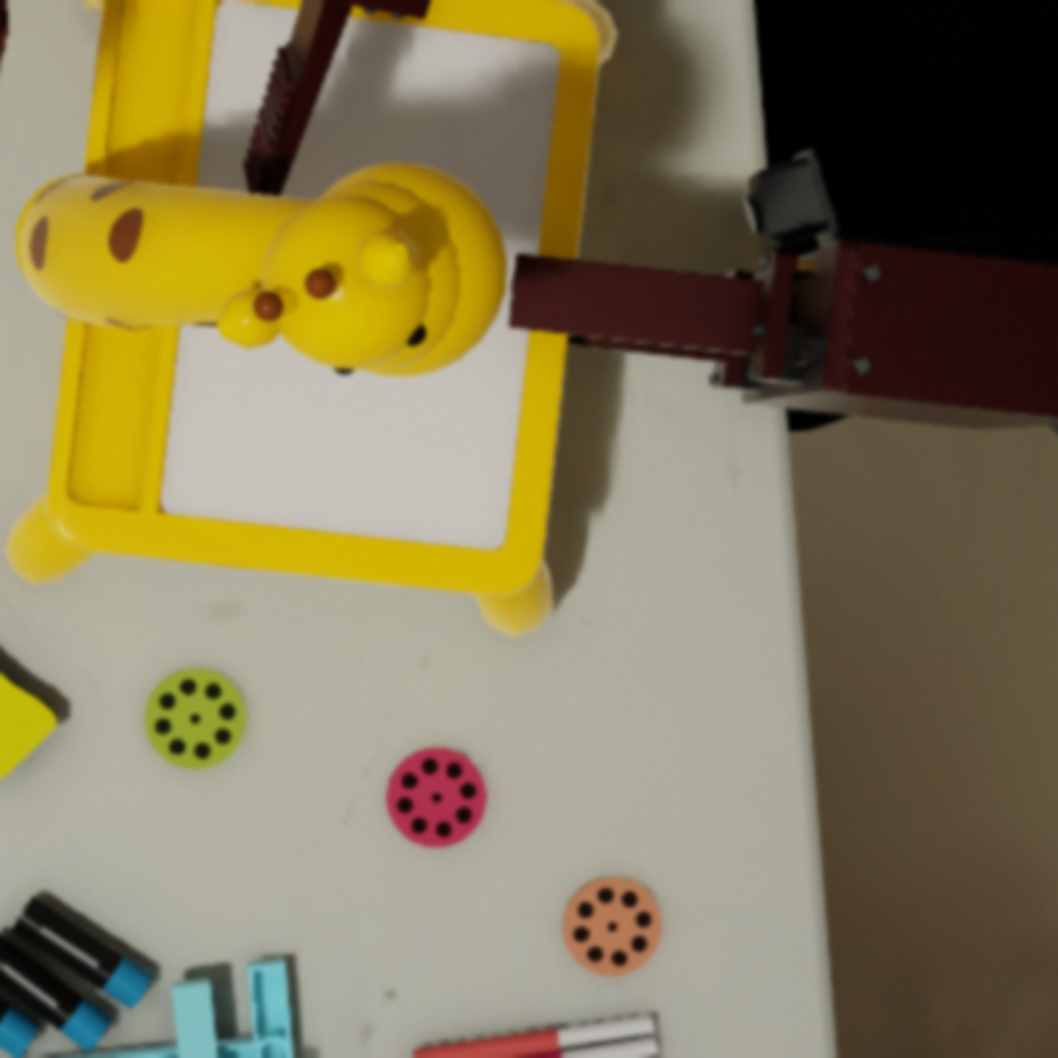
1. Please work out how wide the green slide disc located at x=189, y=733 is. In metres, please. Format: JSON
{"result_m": 0.033}
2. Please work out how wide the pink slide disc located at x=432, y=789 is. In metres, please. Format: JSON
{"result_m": 0.034}
